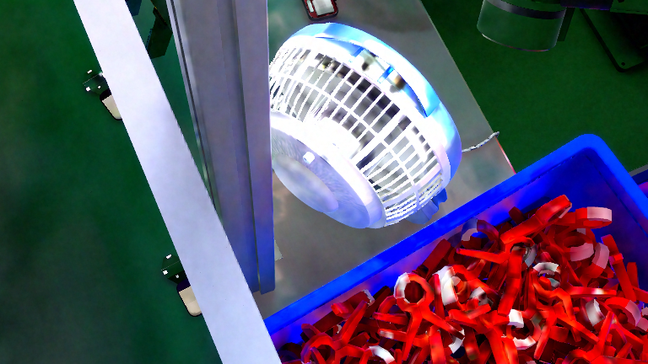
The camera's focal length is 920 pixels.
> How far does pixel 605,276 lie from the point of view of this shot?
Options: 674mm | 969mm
969mm
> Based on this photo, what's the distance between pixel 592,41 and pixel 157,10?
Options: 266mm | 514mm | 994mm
994mm
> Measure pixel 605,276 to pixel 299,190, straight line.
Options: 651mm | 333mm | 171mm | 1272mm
333mm
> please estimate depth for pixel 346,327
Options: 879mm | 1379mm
879mm
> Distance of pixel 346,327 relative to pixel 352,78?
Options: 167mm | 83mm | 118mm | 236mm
236mm
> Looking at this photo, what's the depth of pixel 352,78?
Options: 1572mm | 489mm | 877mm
877mm
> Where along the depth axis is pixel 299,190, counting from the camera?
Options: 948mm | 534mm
948mm
